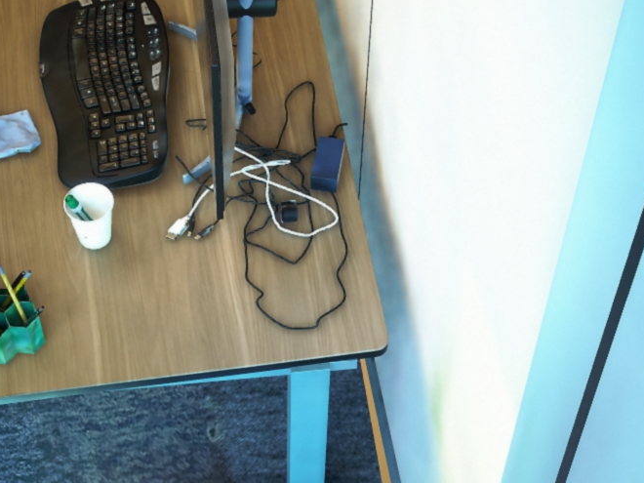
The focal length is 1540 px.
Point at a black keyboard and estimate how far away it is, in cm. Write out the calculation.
Position in the image: (125, 133)
Endpoints: (45, 98), (168, 85)
Apparent size = sqrt((168 - 45)^2 + (98 - 85)^2) = 124 px
Real size: about 24.4 cm
Distance from the camera = focal length * real size / apparent size = 1540 * 24.4 / 124 = 303.0 cm
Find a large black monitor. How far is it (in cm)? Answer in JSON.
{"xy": [209, 35], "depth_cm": 246.7}
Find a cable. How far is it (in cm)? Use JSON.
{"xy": [261, 165], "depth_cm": 288.4}
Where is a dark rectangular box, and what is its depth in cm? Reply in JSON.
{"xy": [329, 177], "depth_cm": 290.0}
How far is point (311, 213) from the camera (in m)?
2.900
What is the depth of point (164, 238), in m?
2.851
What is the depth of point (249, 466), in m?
3.399
